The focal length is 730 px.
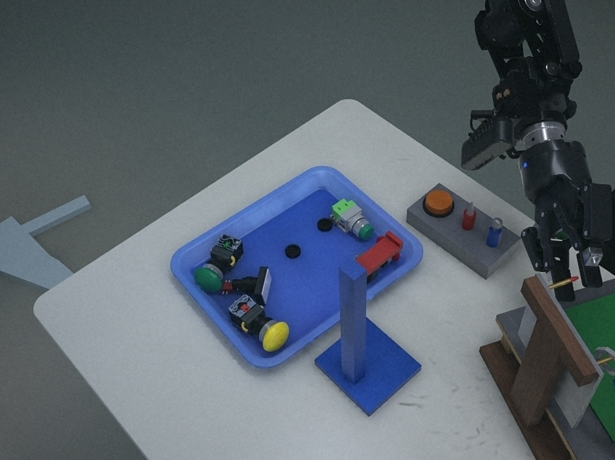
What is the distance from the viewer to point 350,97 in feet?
7.52

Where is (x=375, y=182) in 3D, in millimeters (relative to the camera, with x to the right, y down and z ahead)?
(102, -72, 1095)

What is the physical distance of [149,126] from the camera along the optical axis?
2.26 metres

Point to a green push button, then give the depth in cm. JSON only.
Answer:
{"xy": [208, 277], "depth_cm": 95.4}

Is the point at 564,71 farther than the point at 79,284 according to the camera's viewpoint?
No

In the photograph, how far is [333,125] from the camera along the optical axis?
1177mm

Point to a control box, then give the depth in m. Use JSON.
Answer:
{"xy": [446, 220], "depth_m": 1.003}

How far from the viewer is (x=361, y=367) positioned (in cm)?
85.8

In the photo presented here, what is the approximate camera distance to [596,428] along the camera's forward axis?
2.533 feet

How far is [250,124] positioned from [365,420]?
1.50 m

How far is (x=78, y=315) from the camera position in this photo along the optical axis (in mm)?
975

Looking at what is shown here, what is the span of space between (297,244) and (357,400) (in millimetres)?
254

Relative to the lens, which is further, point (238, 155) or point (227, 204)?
point (238, 155)

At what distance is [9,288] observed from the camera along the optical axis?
6.229 ft

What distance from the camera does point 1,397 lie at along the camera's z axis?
5.595ft

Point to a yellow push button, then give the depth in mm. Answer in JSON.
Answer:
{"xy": [278, 335], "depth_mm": 897}

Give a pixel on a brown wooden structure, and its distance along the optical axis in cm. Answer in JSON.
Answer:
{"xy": [526, 387], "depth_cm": 79.8}

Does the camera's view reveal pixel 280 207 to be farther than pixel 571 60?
Yes

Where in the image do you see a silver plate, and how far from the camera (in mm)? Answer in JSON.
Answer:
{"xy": [579, 400], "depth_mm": 716}

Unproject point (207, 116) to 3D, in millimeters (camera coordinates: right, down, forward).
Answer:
(-311, -355, 2273)

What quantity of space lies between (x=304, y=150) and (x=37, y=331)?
101.2 centimetres

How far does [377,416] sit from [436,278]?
8.49 inches

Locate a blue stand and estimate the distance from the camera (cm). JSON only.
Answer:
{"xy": [373, 367], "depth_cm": 88.9}
